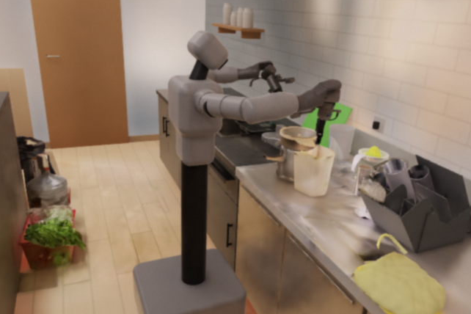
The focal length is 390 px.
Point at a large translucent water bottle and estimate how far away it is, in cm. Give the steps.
Pixel: (42, 194)
Edges: (45, 154), (49, 206)
Size in pixels = √((49 − 45)² + (206 − 154)²) = 52 px
True size ≈ 36.7 cm
Depth = focal length × true size ÷ size in pixels = 390 × 36.7 ÷ 52 = 275.3 cm
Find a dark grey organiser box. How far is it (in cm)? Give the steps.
Pixel: (429, 221)
Edges: (371, 218), (465, 187)
Size in pixels = √((465 − 371)² + (218 − 187)²) = 99 px
True size ≈ 36.8 cm
Depth = focal length × true size ÷ size in pixels = 390 × 36.8 ÷ 99 = 145.0 cm
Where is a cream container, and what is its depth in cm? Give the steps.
Pixel: (315, 162)
Edges: (314, 148), (314, 196)
Size in pixels = 196 − 148 = 48 px
True size ≈ 23.8 cm
Depth = focal length × true size ÷ size in pixels = 390 × 23.8 ÷ 48 = 193.4 cm
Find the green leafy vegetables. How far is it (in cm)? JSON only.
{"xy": [48, 222], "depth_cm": 250.9}
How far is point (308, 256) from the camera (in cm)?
155.5
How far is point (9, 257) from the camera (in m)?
2.211
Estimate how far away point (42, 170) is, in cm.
278.4
